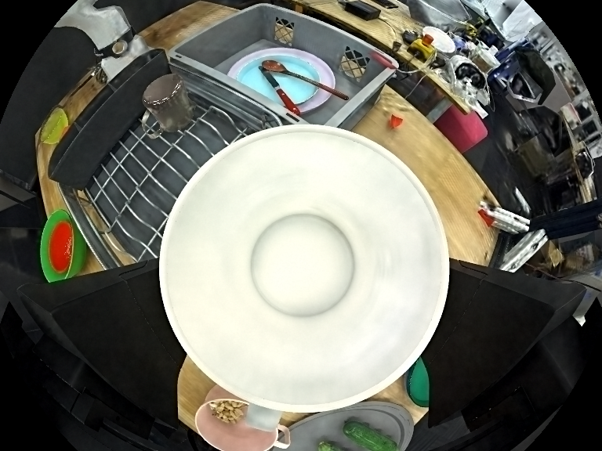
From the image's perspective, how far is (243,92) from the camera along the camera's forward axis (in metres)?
0.276

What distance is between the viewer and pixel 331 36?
1.166 feet

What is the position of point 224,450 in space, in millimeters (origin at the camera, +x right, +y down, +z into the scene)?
(-120, 355, 197)

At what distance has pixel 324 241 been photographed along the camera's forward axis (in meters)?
0.126

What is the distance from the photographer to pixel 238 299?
8.7 centimetres

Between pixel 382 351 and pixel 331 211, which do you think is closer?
pixel 382 351

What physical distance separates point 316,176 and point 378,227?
30 millimetres

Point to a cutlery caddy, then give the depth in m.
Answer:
(123, 99), 0.248 m

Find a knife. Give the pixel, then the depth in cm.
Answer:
[288, 101], 37.3 cm

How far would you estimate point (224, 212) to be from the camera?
7.1cm

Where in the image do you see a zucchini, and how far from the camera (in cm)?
(366,439), 25.8 cm

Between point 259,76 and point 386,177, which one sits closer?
point 386,177

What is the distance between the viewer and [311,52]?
424mm

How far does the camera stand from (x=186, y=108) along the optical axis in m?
0.303

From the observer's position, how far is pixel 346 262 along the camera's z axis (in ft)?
0.408

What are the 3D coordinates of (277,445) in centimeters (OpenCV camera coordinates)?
(-3.6, 34.1, 21.4)

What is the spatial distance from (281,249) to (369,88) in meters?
0.322

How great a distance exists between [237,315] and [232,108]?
345 mm

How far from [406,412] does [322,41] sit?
0.840 m

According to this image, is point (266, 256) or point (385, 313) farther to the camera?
point (266, 256)
